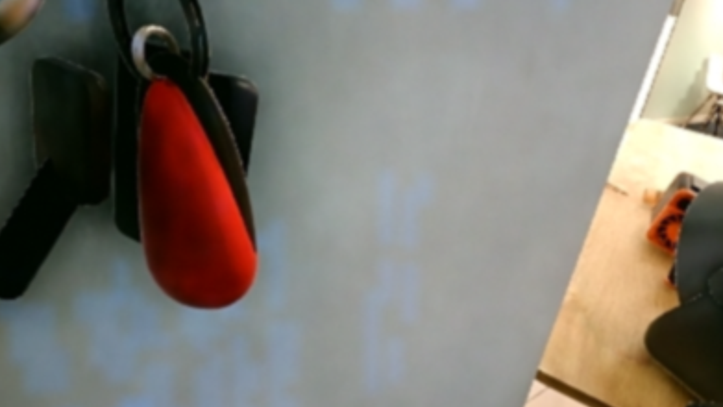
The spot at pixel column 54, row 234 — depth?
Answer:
106 millimeters.
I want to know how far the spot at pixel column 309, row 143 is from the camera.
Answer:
153 millimeters.
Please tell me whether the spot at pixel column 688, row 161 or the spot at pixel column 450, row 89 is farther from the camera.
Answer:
The spot at pixel column 688, row 161.
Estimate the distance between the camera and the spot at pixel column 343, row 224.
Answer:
176 millimeters.
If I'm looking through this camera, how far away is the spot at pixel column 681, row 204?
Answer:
510 millimeters.
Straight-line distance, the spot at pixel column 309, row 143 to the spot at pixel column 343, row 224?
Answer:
37 millimeters.
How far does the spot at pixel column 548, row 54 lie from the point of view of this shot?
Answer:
194 millimeters.
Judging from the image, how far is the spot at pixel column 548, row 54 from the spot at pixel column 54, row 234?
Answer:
185 millimeters.
